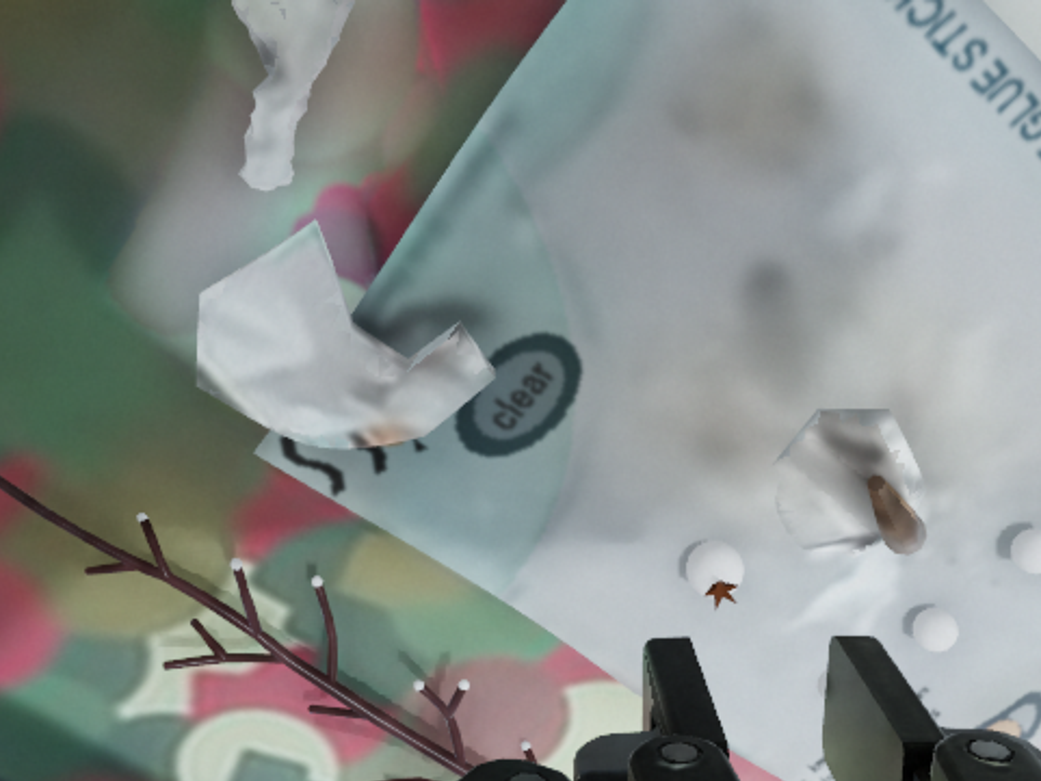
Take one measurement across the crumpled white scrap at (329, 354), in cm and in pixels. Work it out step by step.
Actual size ≈ 4.9 cm
Opposite edges: (221, 279), (434, 427)
Apparent size = √((434 − 221)² + (427 − 279)²) = 259 px
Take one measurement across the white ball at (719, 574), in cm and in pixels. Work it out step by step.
Actual size ≈ 1.3 cm
Opposite edges: (694, 549), (735, 590)
Apparent size = √((735 − 694)² + (590 − 549)²) = 58 px
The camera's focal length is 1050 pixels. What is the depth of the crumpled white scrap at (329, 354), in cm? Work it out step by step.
Depth = focal length × actual size / apparent size = 1050 × 4.9 / 259 = 19.9 cm
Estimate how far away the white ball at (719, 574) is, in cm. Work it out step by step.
Depth = focal length × actual size / apparent size = 1050 × 1.3 / 58 = 23.5 cm
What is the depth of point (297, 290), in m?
0.198
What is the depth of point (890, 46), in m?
0.184
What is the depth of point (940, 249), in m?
0.204
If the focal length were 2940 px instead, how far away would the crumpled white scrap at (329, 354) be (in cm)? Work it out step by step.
Depth = focal length × actual size / apparent size = 2940 × 4.9 / 259 = 55.6 cm
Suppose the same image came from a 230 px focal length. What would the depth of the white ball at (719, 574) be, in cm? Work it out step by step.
Depth = focal length × actual size / apparent size = 230 × 1.3 / 58 = 5.2 cm
